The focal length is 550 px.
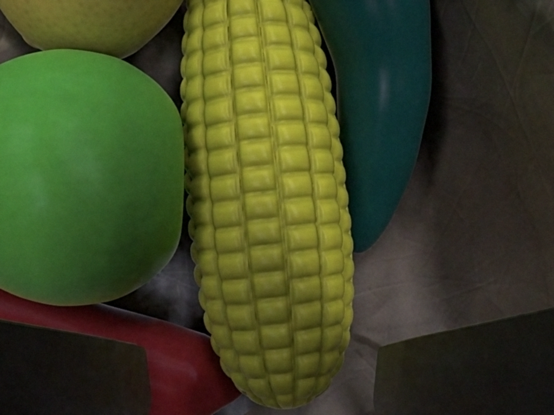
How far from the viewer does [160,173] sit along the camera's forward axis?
8.6 cm

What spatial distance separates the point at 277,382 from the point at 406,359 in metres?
0.032

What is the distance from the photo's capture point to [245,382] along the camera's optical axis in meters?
0.097

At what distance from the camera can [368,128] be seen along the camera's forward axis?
103mm

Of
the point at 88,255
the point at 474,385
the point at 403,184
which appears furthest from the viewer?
the point at 403,184

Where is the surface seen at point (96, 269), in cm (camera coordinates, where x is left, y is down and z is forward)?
(2.8, 0.9, 8.4)

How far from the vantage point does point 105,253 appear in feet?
0.272

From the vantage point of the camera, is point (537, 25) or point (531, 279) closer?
point (537, 25)

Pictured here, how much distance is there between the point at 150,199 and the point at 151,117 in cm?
1.3

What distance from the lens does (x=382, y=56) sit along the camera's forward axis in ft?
0.322

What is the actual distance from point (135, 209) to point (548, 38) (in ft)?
0.222

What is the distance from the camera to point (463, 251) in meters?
0.120

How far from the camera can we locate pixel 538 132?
0.314 feet

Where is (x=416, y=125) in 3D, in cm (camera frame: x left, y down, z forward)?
(-2.7, -1.6, 10.4)

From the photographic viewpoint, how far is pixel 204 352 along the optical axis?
106mm

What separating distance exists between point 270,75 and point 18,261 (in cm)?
4.9

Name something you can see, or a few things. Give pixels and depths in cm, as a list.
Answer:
- yellow toy corn (251, 283): 9.2 cm
